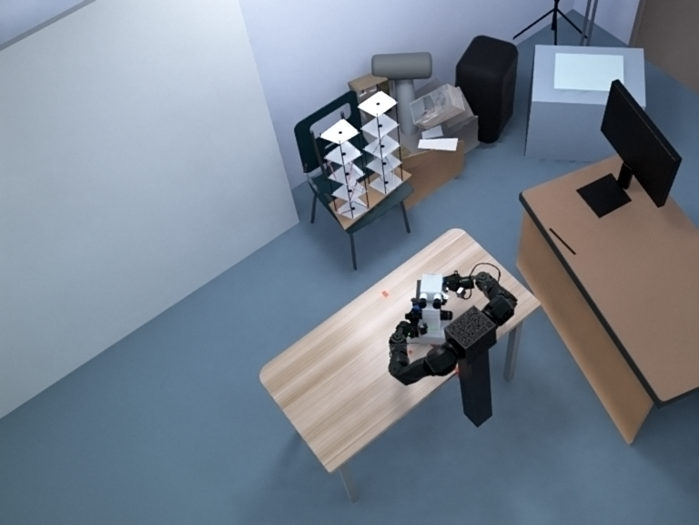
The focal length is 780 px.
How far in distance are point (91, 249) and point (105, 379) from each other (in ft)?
2.860

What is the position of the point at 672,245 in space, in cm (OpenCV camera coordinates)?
(147.8, -7.7, 358.5)

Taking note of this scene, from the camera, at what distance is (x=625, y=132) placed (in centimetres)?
358.9

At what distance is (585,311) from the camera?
373.1 cm

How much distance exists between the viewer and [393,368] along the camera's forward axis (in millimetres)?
3064

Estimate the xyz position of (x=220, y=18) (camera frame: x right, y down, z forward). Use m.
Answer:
(-0.561, -1.061, 3.412)

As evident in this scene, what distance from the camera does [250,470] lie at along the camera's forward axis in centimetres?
398.0

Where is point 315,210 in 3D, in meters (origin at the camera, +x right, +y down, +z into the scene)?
(-0.201, -0.309, 4.621)

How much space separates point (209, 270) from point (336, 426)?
1.614 metres

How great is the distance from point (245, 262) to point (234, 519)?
1.513 meters

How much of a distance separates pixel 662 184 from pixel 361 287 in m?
1.746

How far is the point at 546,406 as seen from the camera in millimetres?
3995

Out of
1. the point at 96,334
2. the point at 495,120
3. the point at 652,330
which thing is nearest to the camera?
the point at 652,330

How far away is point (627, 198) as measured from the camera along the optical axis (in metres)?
3.745

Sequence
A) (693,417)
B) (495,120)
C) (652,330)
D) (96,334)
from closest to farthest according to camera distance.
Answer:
(652,330)
(693,417)
(96,334)
(495,120)

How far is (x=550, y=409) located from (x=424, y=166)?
1.538 meters

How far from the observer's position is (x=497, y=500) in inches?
148.40

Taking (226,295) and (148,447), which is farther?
(226,295)

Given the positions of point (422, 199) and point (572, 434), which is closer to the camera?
point (572, 434)

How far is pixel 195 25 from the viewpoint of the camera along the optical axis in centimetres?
335.5

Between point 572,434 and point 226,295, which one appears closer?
point 572,434

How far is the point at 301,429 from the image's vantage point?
3.297m

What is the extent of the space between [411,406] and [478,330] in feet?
1.931
